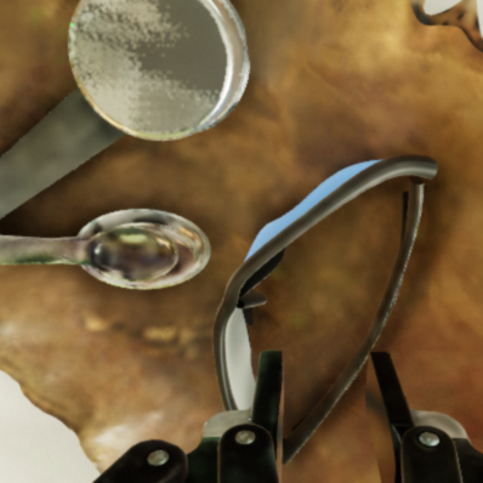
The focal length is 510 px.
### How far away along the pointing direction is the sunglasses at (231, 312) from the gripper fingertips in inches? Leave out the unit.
0.7

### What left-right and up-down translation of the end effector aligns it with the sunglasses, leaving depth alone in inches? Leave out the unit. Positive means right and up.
[-1.2, 0.5]

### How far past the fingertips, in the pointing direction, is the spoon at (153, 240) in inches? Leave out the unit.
2.1

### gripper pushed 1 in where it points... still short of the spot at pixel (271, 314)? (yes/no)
Yes

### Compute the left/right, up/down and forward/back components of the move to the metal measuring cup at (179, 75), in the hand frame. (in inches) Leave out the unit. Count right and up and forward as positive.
[-1.7, 3.5, 0.6]

